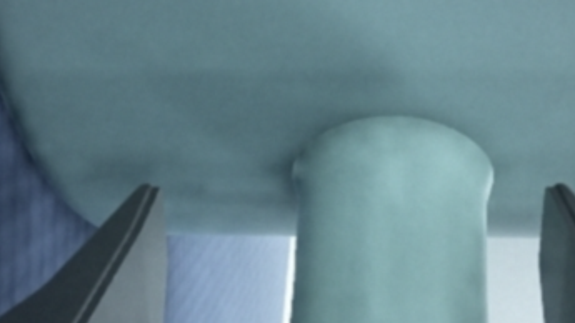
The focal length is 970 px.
What's the z-distance of pixel [187, 175] from the camera? I need it in m. Roughly is fine. Number only.
Answer:
0.15
What distance is pixel [539, 207] from the camera at? I need it in m. Roughly is fine. Number only.
Answer:
0.15
Estimate the distance that separates pixel [232, 95] and pixel [187, 175]. I need it in m. Roughly is fine. Number only.
Answer:
0.02
What's the z-distance of pixel [520, 207] from the camera? I need it in m. Roughly is fine. Number only.
Answer:
0.15
how far pixel [520, 207] from pixel [105, 307]
I need it in m. Roughly is fine. Number only.
Answer:
0.08
